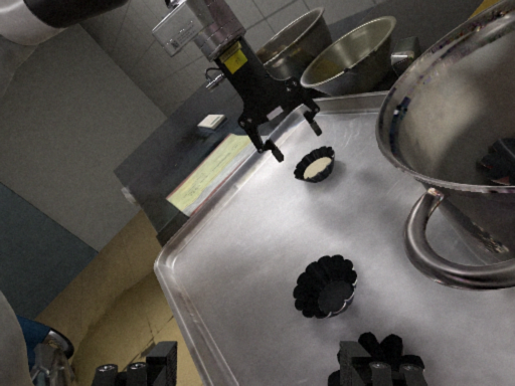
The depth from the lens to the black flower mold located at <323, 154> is 47.9 cm.
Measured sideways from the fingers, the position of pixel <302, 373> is 3.7 cm right.
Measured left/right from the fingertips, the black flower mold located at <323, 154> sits 9.3 cm right.
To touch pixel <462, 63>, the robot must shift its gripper 16.2 cm right, 18.7 cm up and 10.5 cm forward.
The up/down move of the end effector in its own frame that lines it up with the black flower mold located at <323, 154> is 16.3 cm up.
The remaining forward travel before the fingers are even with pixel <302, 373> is 14.4 cm.
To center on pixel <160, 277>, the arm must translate left.
